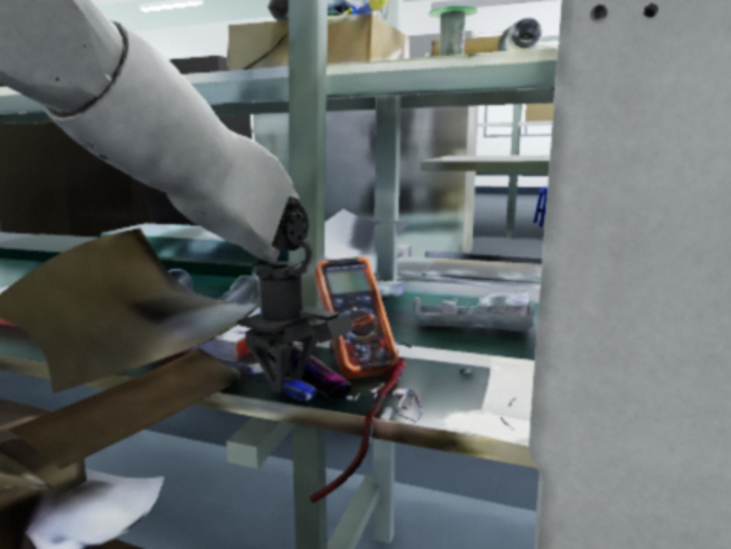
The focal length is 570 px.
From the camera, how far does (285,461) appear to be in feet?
6.352

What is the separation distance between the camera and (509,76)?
84.3 cm

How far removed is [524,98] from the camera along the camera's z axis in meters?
1.263

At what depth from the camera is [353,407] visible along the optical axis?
733 millimetres

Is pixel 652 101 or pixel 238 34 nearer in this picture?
pixel 652 101

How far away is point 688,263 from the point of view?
30.6 cm

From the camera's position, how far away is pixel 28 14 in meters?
0.359

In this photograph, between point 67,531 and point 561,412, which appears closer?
point 561,412

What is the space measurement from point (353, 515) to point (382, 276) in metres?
0.593

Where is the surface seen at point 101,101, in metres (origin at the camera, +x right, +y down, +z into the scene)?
(-0.204, -0.133, 0.423)

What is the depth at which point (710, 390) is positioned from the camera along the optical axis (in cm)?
31.6

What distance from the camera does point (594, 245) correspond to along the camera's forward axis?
31.7 cm

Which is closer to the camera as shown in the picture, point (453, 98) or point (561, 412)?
point (561, 412)

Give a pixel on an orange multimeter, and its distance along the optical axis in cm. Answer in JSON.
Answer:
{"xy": [340, 283], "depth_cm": 86.6}

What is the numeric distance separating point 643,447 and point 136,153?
425 millimetres

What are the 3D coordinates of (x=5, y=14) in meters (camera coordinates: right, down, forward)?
(-0.233, -0.168, 0.350)

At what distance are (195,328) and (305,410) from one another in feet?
0.597

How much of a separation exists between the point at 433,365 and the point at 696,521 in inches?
21.45

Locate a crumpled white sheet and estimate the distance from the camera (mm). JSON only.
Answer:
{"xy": [70, 532], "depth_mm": 829}
